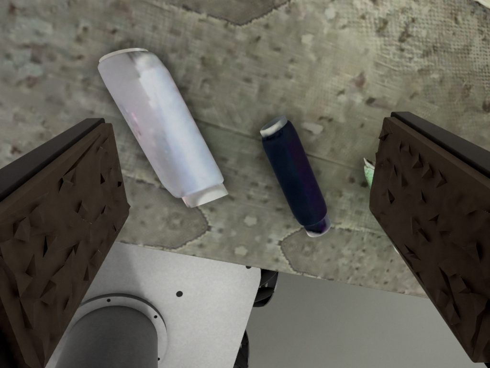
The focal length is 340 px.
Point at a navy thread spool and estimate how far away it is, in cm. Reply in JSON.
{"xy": [287, 163], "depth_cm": 13.5}
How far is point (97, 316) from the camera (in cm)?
56.7
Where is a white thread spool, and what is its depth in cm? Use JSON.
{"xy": [153, 98], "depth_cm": 11.9}
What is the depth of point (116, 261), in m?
0.594
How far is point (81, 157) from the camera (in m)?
0.062
